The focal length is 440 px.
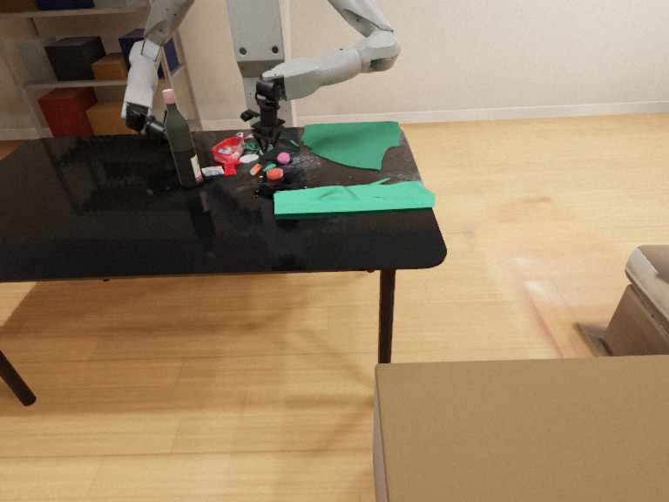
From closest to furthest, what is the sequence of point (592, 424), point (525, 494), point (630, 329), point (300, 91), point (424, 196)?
point (525, 494) → point (592, 424) → point (424, 196) → point (300, 91) → point (630, 329)

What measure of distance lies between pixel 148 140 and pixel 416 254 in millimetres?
1222

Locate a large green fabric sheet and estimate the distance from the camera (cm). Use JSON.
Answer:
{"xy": [349, 142], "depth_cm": 162.0}

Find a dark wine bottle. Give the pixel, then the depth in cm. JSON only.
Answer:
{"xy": [179, 145], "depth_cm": 132.1}

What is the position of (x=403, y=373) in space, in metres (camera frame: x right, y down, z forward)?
(0.167, 0.295, 1.062)

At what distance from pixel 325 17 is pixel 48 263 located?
8.622 ft

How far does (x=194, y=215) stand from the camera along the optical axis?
1.274 m

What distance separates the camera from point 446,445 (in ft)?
2.994

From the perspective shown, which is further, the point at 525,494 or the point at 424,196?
the point at 424,196

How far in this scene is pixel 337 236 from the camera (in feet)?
3.805

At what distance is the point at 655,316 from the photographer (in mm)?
1350

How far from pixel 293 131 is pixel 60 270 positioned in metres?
0.987

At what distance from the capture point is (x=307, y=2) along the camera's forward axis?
299.9 centimetres

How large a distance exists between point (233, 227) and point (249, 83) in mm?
811

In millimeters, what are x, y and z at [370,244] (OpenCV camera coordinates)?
(92, -17, 1126)

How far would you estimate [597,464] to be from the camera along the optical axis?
34.24 inches

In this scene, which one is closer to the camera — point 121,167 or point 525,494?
point 525,494

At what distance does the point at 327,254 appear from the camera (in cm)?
110.2

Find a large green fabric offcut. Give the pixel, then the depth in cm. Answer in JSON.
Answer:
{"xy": [346, 197], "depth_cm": 130.4}

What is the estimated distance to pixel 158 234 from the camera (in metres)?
1.206
